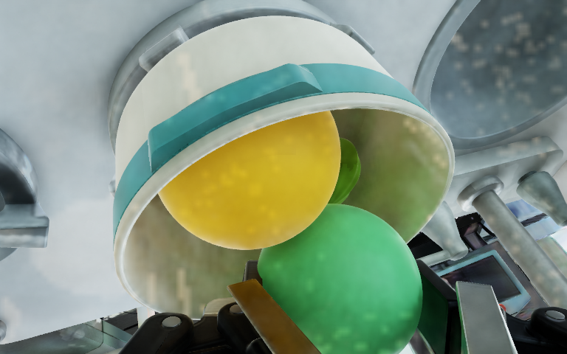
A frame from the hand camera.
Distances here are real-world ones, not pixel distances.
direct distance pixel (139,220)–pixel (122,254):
4.7 cm
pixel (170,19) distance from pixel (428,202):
12.7 cm
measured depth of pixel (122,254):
11.8 cm
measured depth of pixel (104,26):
15.2 cm
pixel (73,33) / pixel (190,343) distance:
12.1 cm
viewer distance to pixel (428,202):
16.4 cm
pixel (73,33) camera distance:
15.1 cm
